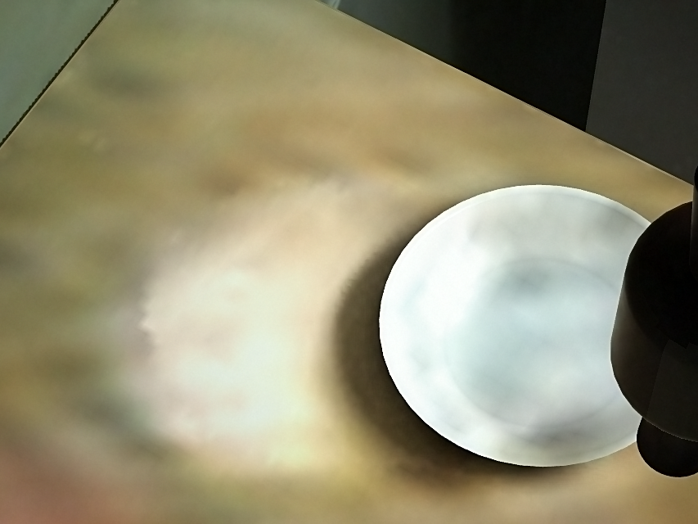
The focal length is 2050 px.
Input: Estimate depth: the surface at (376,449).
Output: Around 627 mm
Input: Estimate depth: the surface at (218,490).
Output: Around 622 mm
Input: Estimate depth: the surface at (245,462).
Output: Around 626 mm
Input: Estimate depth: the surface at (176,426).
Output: Around 632 mm
